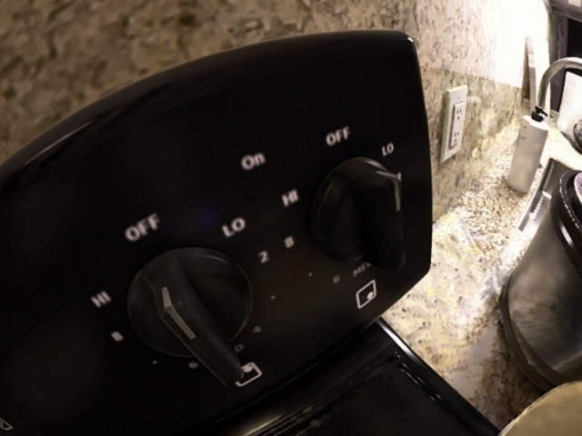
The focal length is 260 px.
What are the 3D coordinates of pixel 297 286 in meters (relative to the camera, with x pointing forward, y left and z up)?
(0.104, -0.003, -0.028)

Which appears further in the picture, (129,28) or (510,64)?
(510,64)

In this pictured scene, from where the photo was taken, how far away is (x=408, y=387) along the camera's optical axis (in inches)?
8.44

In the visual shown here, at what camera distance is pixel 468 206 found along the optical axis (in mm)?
470

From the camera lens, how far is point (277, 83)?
0.074 m

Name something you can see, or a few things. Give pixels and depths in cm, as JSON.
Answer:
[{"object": "burner knob", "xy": [182, 287], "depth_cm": 6.1}, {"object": "white soap bottle", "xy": [519, 170], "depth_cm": 44.5}]

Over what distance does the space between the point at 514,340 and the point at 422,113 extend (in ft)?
1.097

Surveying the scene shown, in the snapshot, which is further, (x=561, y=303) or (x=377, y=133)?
(x=561, y=303)

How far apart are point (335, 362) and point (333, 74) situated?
10.21 inches

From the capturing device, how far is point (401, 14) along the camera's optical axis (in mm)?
190

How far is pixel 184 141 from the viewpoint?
6.7 centimetres

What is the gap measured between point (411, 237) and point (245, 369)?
0.360ft

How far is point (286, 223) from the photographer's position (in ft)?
0.301

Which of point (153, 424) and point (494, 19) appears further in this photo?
point (494, 19)

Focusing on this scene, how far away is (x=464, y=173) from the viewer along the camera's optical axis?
451mm

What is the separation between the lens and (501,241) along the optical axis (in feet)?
1.261

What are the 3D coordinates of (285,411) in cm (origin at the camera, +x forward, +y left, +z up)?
(21.1, 0.5, -19.2)

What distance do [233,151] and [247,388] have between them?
4.35 inches
